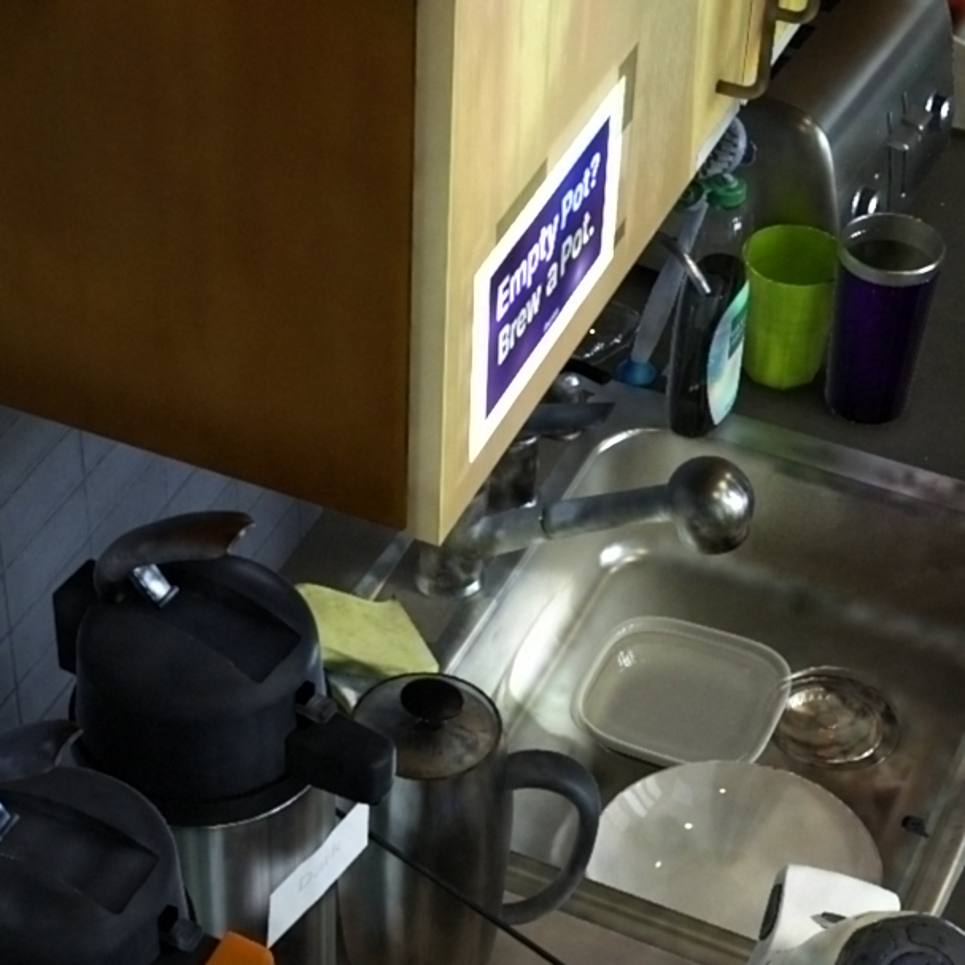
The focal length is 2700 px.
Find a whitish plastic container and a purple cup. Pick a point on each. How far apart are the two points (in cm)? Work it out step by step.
Whitish plastic container: pixel (678, 708), depth ≈ 210.9 cm
Purple cup: pixel (867, 372), depth ≈ 216.6 cm
Gap in the image plane ≈ 30.9 cm
Depth gap = 216.6 − 210.9 = 5.7 cm
Total distance = √(gap in the image plane² + depth gap²) = √(30.9² + 5.7²) = 31.4 cm
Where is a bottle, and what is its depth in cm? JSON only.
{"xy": [689, 372], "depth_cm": 212.4}
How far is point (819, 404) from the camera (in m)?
2.226
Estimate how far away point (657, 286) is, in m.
2.192
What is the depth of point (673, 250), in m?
1.987
